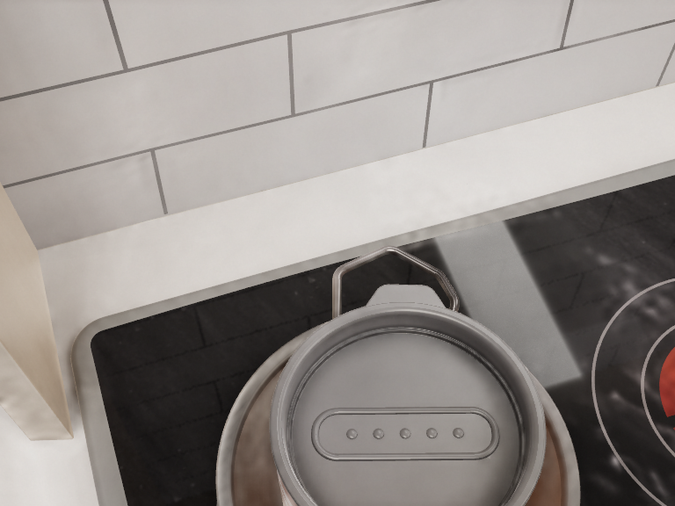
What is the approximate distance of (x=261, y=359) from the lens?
0.991 ft

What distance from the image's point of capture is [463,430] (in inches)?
9.03

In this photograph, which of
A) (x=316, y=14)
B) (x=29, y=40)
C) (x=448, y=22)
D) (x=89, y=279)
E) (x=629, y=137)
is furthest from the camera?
(x=629, y=137)

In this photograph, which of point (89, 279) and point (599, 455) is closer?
point (599, 455)

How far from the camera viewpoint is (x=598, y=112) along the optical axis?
36.2 centimetres

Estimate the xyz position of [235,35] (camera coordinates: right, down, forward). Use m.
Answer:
(-0.030, -0.065, 0.278)

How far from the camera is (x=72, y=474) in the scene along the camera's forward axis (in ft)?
0.939

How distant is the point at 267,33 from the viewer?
0.282 meters

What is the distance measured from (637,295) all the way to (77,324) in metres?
0.188

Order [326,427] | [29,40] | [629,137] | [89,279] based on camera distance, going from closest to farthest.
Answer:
[326,427], [29,40], [89,279], [629,137]

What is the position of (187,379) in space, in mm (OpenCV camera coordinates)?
(-48, 40, 299)

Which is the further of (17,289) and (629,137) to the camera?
(629,137)

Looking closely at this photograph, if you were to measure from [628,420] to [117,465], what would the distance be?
0.157 m

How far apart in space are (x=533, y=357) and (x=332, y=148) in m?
0.102

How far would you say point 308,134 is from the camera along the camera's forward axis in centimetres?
32.6

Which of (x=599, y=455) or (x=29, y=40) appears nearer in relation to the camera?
(x=29, y=40)

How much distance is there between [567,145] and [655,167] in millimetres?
33

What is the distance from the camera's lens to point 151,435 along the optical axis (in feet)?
0.946

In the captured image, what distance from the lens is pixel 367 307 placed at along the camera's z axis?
23.9 cm

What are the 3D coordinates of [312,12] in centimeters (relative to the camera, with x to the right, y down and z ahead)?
(-0.8, -7.2, 28.0)

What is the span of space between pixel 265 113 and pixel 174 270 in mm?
64

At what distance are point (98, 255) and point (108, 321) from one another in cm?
3.0

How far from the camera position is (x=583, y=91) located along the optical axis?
35.6cm
